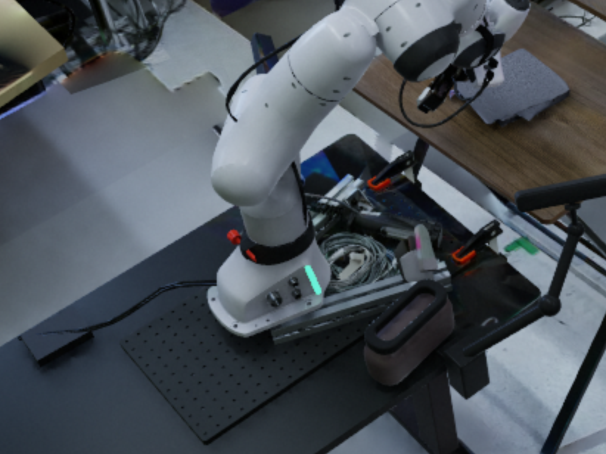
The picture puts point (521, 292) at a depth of 7.9 ft.
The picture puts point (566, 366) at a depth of 10.4 ft.
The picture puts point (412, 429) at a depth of 10.1 ft.
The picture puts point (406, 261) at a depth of 7.8 ft.
